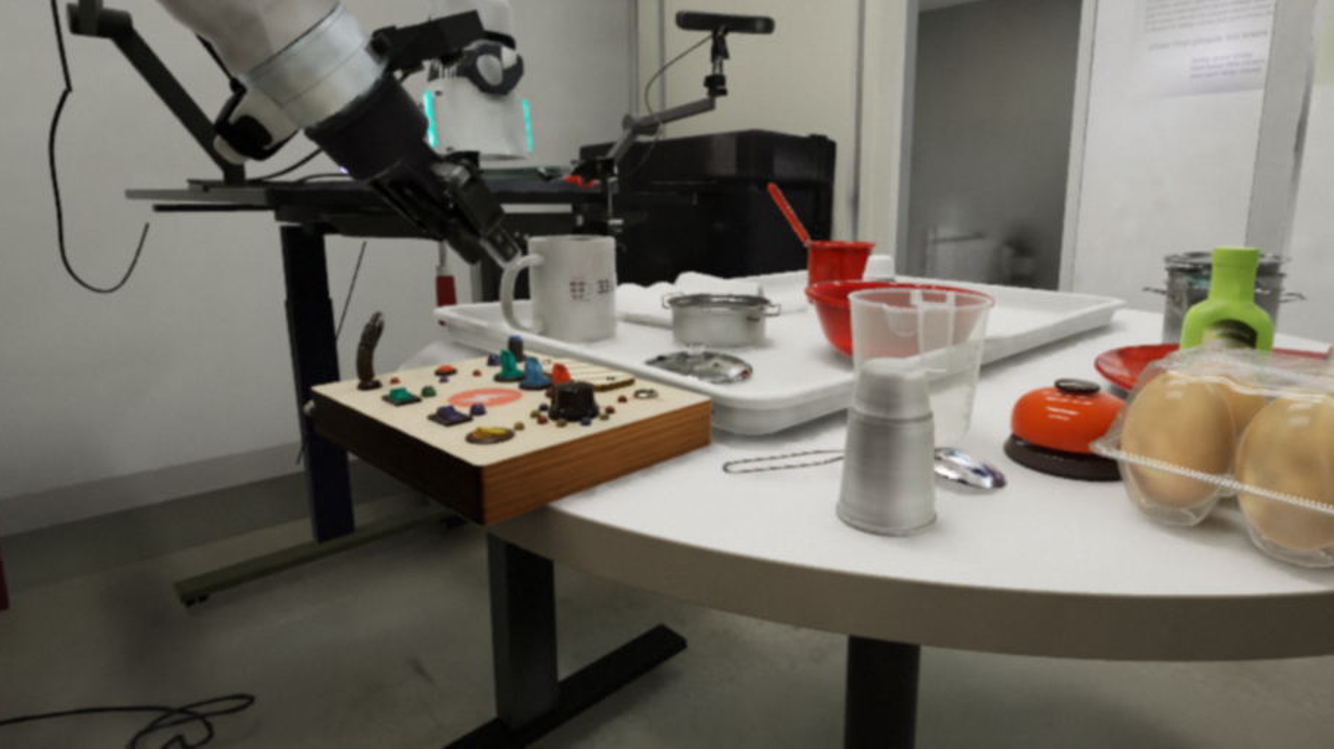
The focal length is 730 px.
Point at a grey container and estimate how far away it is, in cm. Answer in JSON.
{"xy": [896, 407], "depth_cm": 30.9}
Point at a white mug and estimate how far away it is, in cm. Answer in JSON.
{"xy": [589, 315], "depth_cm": 68.4}
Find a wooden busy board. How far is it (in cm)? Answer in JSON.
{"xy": [536, 420], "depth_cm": 37.4}
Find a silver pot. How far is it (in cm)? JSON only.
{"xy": [714, 329], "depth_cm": 66.2}
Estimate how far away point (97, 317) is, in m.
1.953
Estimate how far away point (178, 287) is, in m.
2.063
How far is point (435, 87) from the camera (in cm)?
101.7
